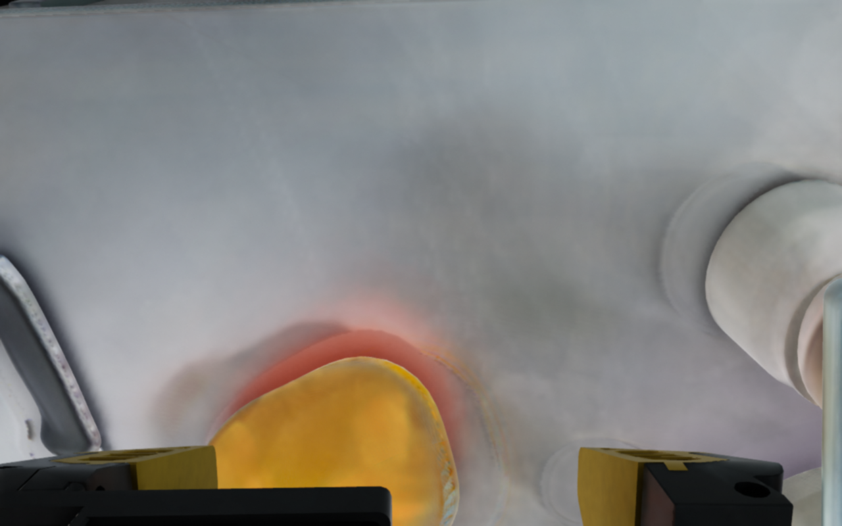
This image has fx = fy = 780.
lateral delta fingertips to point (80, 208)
left 16.7 cm

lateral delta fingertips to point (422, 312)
right 0.7 cm

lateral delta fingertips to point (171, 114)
left 11.4 cm

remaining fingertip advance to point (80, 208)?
about 19.9 cm

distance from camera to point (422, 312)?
about 42.0 cm

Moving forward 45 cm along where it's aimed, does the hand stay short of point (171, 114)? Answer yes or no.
no

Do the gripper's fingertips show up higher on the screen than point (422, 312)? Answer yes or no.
no

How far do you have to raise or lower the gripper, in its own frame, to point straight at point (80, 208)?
up 5.1 cm

